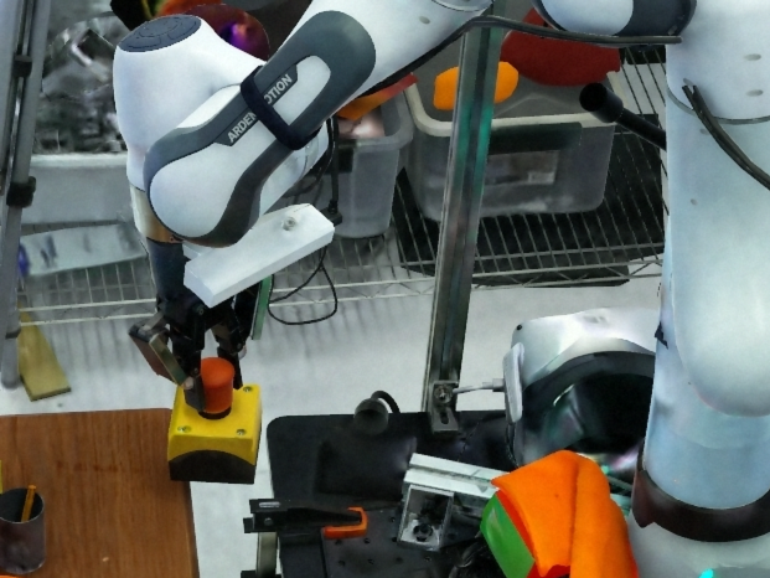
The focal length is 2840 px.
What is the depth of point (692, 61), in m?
2.030
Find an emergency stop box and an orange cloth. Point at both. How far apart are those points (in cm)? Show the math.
Emergency stop box: at (192, 449), depth ≈ 245.3 cm
Orange cloth: at (551, 517), depth ≈ 233.0 cm
Difference across the image ≈ 31.1 cm
Depth difference = 245.3 - 233.0 = 12.3 cm
Straight-line distance = sqrt(difference across the image^2 + depth difference^2) = sqrt(31.1^2 + 12.3^2) = 33.4 cm
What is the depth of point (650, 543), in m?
2.341
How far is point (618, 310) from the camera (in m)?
2.593
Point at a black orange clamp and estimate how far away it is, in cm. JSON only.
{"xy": [273, 510], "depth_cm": 247.4}
